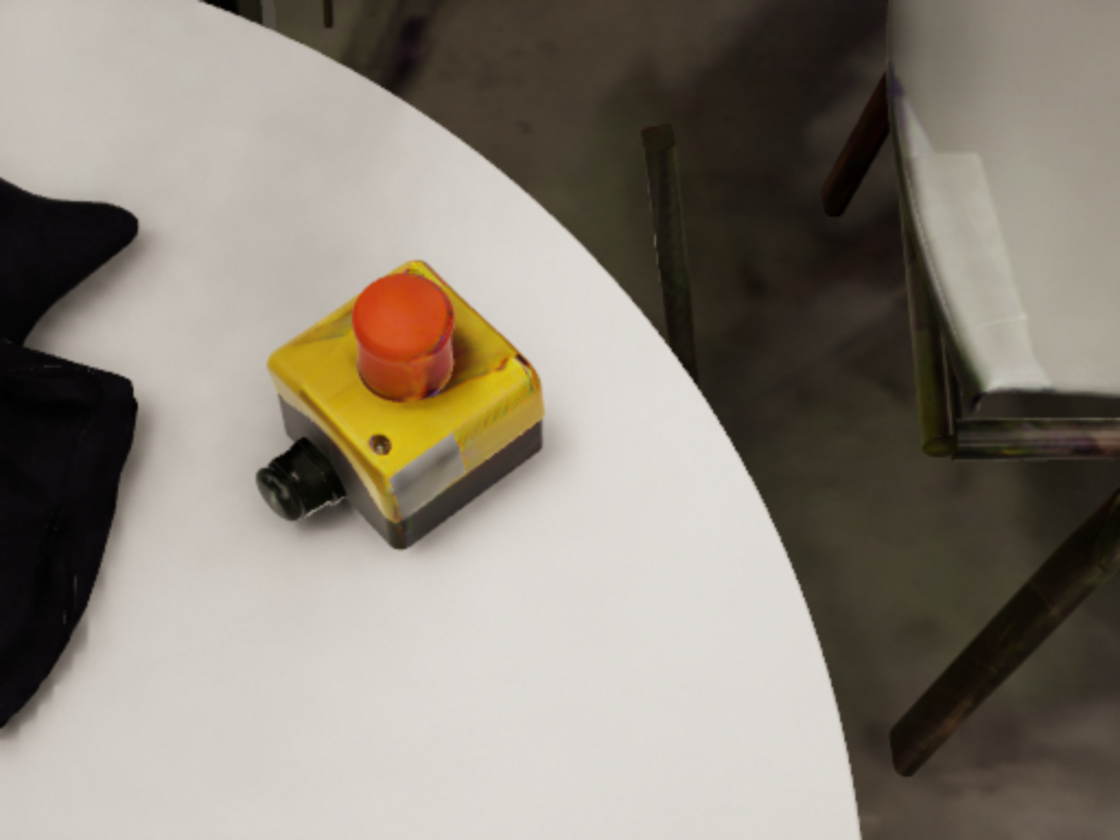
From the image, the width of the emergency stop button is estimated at 11.1 cm.
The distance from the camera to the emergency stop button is 80.0 cm.
